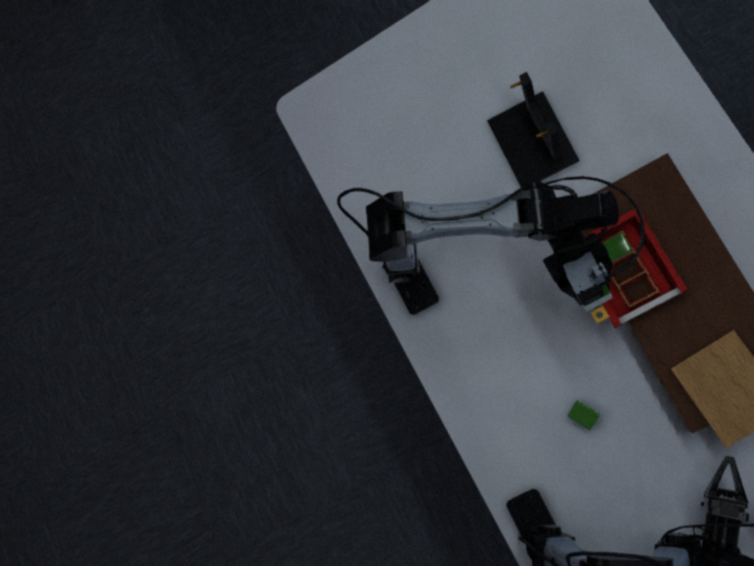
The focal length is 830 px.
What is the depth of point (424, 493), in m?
2.459
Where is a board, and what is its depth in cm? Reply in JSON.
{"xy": [725, 406], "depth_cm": 150.6}
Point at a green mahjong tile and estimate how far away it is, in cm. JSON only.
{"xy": [582, 414], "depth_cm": 163.4}
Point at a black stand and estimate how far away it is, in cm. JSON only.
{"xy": [519, 128], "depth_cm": 175.7}
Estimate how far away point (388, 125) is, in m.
1.842
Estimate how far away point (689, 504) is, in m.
1.589
